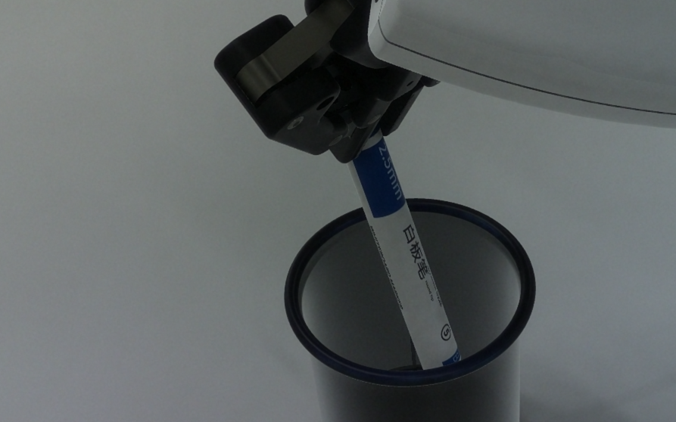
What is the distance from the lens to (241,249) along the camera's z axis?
1.997 ft

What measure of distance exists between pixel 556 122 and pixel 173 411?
0.261 meters

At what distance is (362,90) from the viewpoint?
378 mm

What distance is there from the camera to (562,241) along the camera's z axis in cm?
59.2

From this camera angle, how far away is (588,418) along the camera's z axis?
0.515 meters

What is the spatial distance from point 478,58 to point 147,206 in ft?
1.457

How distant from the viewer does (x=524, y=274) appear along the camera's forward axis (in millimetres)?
442

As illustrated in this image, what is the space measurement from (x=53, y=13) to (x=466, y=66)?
2.003 feet

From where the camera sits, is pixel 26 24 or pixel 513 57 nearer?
pixel 513 57

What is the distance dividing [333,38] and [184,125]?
1.241ft

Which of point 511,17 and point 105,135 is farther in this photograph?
point 105,135

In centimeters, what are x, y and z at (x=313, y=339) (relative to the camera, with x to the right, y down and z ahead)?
(-0.8, 4.5, 42.9)

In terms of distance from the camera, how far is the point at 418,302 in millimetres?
456

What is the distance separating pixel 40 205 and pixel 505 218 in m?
0.244

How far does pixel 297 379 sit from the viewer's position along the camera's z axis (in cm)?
54.5

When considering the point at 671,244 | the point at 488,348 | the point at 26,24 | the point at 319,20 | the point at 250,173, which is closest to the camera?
the point at 319,20

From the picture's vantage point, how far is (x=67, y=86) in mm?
723

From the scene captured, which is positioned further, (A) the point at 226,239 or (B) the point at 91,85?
(B) the point at 91,85

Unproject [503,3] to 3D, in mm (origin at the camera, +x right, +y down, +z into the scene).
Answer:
(28, -36, 211)

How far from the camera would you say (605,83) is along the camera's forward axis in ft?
0.709

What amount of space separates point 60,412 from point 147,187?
5.87 inches

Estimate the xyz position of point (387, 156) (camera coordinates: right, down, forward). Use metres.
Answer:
(0.018, -0.019, 0.433)

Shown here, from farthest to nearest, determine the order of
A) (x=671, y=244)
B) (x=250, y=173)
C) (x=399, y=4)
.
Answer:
(x=250, y=173) → (x=671, y=244) → (x=399, y=4)
